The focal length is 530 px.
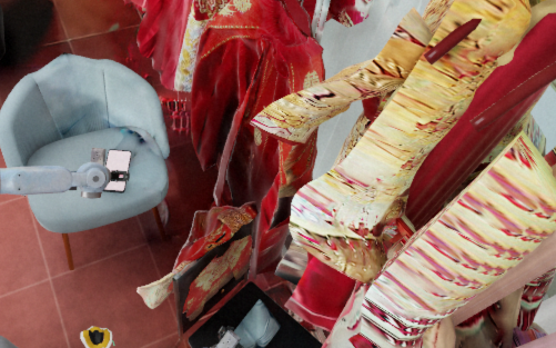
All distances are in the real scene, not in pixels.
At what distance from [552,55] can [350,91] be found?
281 mm

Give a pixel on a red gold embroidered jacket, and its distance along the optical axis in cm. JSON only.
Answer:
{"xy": [226, 217], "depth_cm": 148.0}

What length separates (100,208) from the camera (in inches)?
74.09

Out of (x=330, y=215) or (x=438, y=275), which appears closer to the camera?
(x=438, y=275)

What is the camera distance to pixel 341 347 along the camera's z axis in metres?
1.251

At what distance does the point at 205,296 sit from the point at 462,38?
116.5 centimetres

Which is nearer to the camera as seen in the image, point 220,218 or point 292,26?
point 292,26

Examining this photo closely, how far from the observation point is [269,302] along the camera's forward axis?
1.848 meters

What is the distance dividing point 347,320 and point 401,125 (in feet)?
2.025

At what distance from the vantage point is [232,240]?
151.7 cm

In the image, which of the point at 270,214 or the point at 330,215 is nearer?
the point at 330,215

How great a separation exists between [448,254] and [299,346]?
3.864 feet

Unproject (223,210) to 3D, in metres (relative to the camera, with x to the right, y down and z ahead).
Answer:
(-0.158, 0.106, 1.534)

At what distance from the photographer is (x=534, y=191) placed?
0.612m

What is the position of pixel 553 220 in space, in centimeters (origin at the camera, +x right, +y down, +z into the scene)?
(32.9, 5.5, 63.2)

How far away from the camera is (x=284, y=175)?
1.295 m

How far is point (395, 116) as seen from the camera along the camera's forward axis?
77.1 centimetres

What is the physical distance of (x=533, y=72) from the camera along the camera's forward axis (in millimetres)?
691
